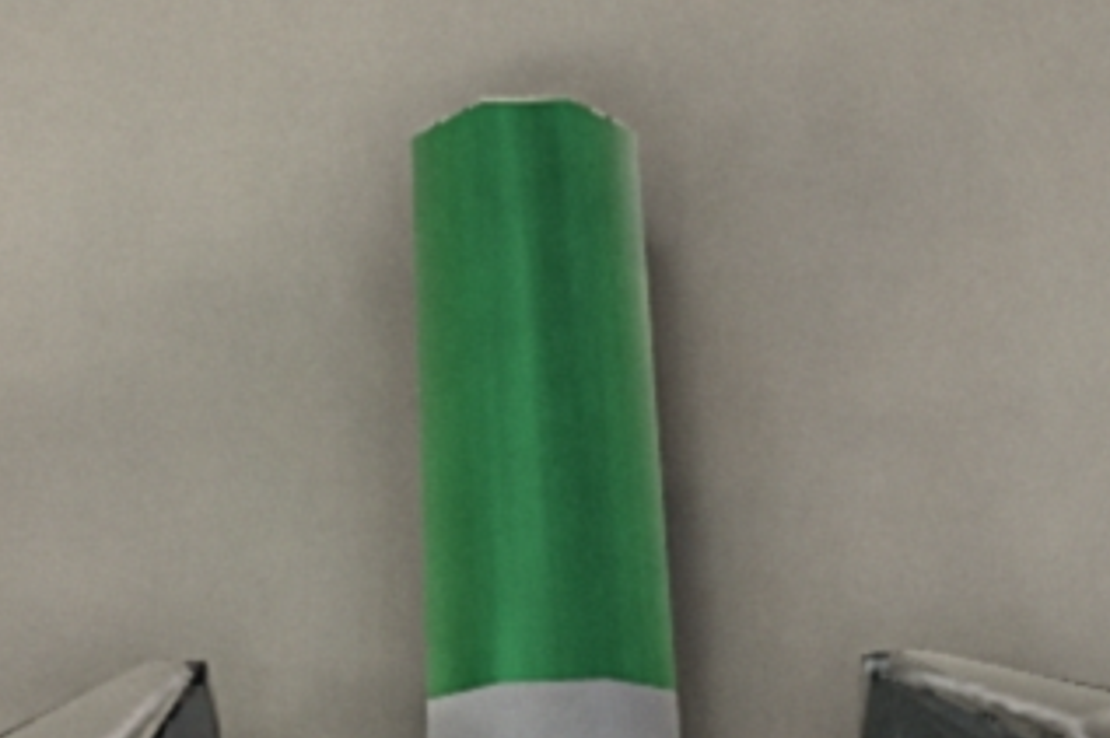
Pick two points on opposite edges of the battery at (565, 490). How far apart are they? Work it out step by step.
Actual size ~ 1.4 cm
Edges: (420, 497), (661, 486)
Size in pixels = sqrt((661 - 420)**2 + (497 - 486)**2) = 241 px
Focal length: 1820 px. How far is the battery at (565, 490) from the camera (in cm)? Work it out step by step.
Depth = focal length * actual size / size in pixels = 1820 * 1.4 / 241 = 10.6 cm
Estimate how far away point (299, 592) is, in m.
0.12
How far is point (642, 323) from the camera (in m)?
0.11
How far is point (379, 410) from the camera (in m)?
0.12
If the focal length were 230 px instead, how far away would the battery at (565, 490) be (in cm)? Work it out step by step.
Depth = focal length * actual size / size in pixels = 230 * 1.4 / 241 = 1.3 cm
